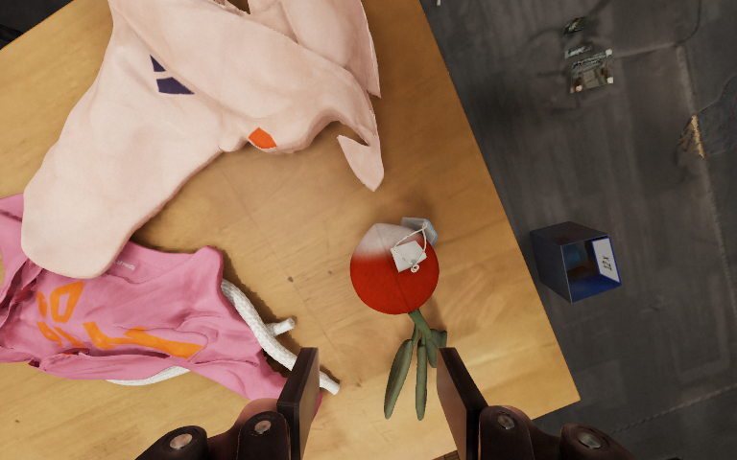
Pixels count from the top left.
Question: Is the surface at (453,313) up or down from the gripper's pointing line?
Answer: down

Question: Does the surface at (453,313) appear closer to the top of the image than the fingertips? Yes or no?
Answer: yes

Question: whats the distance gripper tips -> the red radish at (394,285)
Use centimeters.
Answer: 9.4 cm

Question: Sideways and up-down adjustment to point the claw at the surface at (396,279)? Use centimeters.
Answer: right by 1.7 cm, up by 0.8 cm

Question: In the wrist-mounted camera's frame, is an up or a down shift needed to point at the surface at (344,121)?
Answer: up

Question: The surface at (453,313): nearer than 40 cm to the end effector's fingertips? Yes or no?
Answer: yes

